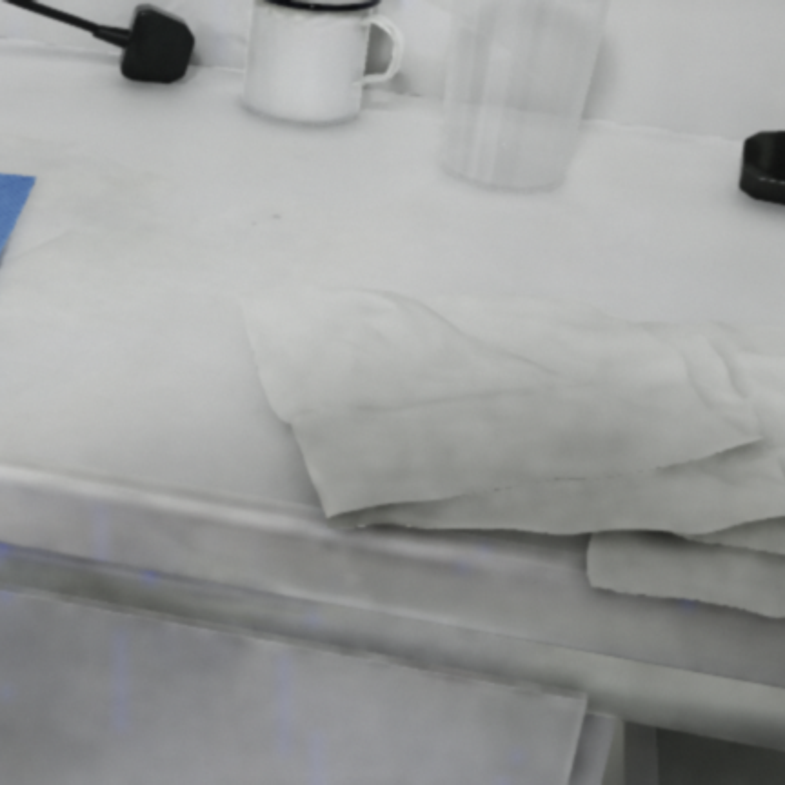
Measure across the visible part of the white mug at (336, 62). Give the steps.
Actual size ≈ 10.2 cm
Opposite edges: (245, 62), (399, 62)
Apparent size = 399 − 245 = 154 px
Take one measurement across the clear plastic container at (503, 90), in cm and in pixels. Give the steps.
Actual size ≈ 8.4 cm
Opposite edges: (445, 85), (584, 98)
Apparent size = √((584 − 445)² + (98 − 85)²) = 140 px
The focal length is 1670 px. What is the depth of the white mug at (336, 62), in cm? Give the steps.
Distance = focal length × actual size / apparent size = 1670 × 10.2 / 154 = 110.6 cm
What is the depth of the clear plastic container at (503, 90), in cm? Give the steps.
Distance = focal length × actual size / apparent size = 1670 × 8.4 / 140 = 100.2 cm
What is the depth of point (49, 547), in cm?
70.1
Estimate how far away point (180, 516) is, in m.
0.68
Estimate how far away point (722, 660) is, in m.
0.66
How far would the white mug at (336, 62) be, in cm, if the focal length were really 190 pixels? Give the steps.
Distance = focal length × actual size / apparent size = 190 × 10.2 / 154 = 12.6 cm
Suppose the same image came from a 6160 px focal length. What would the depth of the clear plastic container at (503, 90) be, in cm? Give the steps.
Distance = focal length × actual size / apparent size = 6160 × 8.4 / 140 = 369.6 cm
